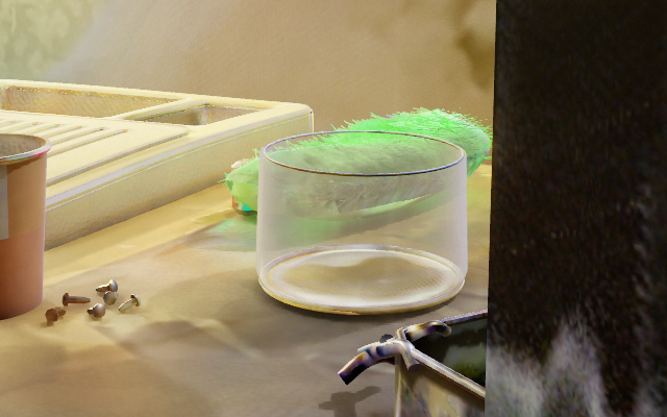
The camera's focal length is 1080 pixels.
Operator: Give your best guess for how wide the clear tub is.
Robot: 107 mm
